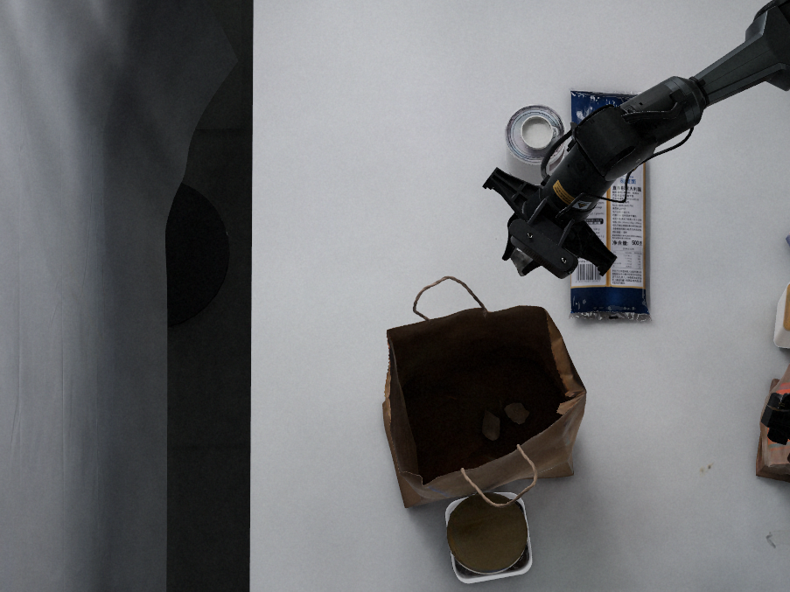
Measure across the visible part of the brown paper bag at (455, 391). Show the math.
Physical span ≈ 22.6 cm
Edges: (384, 391), (586, 391)
Span in the image = 586 - 384 = 202 px
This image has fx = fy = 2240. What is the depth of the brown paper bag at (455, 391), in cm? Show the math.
Depth = focal length × physical span / span in the image = 2240 × 22.6 / 202 = 250.6 cm
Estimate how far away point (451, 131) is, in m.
2.80
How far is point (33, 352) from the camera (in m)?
2.44
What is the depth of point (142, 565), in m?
3.14
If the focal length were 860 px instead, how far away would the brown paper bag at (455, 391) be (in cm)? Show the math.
Depth = focal length × physical span / span in the image = 860 × 22.6 / 202 = 96.2 cm
